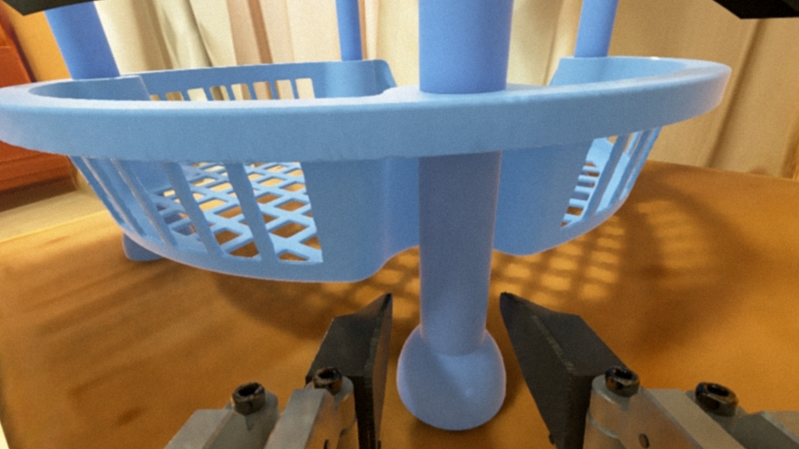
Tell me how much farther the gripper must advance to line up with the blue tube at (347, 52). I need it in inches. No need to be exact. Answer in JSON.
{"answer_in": 9}
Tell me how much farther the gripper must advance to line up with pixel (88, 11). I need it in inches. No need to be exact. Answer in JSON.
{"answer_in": 3}
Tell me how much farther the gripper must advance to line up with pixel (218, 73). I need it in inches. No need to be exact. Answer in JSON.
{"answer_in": 7}
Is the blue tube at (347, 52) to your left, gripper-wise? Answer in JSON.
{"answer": true}
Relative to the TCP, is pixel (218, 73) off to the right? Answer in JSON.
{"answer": false}
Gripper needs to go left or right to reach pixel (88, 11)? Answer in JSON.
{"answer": "left"}
